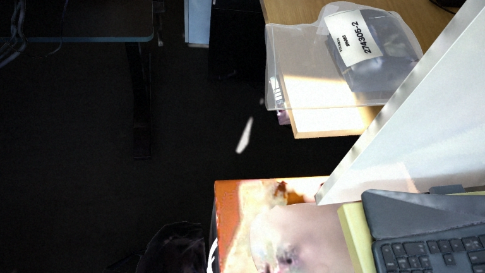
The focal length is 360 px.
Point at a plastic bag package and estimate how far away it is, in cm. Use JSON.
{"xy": [364, 43], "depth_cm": 74.3}
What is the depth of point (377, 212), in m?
0.548
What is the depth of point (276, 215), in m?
0.881
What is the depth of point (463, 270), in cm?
51.2
